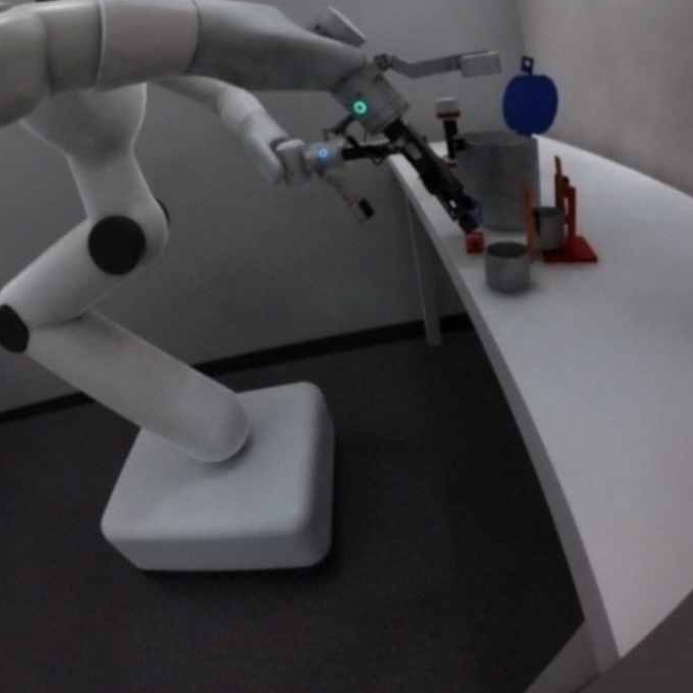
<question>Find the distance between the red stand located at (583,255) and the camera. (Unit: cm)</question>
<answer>roughly 41.8 cm</answer>
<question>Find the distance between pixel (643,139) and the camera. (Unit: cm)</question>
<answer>roughly 66.3 cm</answer>
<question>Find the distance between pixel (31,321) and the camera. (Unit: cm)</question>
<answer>roughly 69.2 cm</answer>
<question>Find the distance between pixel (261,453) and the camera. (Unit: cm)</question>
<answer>roughly 95.3 cm</answer>
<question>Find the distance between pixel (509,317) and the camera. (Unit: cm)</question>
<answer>roughly 35.8 cm</answer>
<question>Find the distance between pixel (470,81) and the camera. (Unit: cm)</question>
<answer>roughly 114.2 cm</answer>
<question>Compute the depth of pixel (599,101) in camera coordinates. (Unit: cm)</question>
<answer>roughly 77.9 cm</answer>
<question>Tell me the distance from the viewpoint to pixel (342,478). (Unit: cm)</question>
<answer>roughly 117.8 cm</answer>
